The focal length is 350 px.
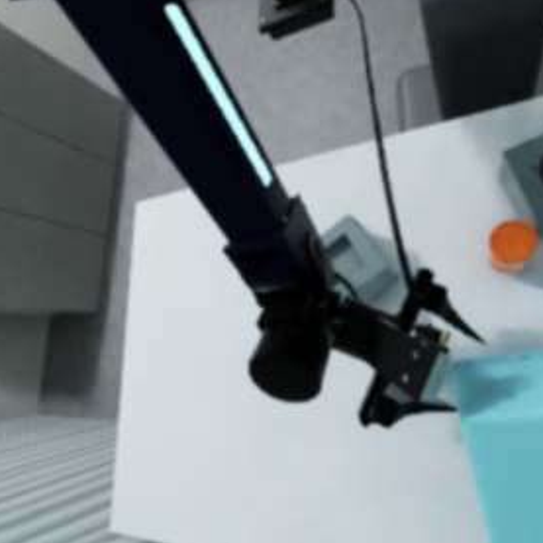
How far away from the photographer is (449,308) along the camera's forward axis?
322 millimetres

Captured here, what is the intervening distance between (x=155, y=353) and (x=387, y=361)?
1.687ft

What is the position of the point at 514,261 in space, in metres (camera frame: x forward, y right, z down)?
(0.321, 0.259, -0.010)

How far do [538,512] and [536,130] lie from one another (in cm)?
42.9

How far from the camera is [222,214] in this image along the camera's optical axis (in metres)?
0.28

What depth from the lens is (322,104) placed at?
1472 mm

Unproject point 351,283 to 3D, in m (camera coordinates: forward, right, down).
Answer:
(0.423, 0.108, 0.014)

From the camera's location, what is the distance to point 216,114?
23.4 centimetres

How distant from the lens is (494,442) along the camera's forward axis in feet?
0.82

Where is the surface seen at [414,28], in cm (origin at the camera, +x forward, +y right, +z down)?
(128.5, 59.4, -98.6)

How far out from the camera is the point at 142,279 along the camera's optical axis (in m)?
0.75

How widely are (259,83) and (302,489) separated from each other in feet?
5.59

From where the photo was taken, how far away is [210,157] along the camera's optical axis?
0.25m

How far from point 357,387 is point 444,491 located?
15.9cm

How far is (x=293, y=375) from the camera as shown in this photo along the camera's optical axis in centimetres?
28.6

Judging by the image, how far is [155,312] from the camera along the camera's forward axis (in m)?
0.72
